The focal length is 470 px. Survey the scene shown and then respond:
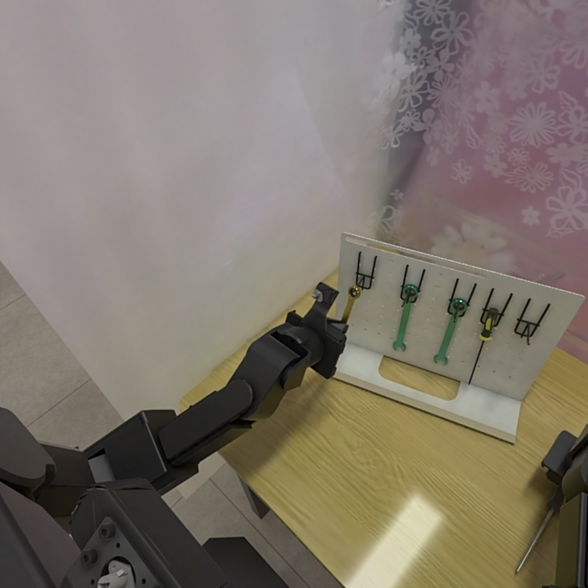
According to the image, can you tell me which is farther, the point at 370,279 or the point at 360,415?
the point at 360,415

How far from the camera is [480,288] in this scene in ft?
2.312

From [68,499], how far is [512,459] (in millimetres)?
661

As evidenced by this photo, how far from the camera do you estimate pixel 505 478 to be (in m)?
0.750

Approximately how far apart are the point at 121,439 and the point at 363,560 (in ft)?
1.286

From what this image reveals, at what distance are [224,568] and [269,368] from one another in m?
0.780

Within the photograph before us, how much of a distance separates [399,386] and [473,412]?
0.435ft

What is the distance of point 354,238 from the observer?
743mm

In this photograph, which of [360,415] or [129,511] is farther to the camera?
[360,415]

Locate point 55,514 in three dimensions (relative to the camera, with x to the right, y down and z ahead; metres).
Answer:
(-0.232, 0.214, 0.454)

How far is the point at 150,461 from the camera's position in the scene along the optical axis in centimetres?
62.2

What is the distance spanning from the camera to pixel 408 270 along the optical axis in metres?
0.740

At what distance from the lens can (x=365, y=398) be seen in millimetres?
852

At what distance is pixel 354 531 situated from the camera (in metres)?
0.713

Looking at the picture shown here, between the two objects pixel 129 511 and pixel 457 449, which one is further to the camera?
pixel 457 449

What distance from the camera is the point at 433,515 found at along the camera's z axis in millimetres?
721

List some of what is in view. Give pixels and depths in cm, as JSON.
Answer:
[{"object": "white pegboard", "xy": [497, 403], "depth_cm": 83.1}, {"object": "green wrench", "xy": [448, 336], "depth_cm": 79.2}]

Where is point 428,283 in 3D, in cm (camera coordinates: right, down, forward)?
(21.3, -1.7, 74.0)
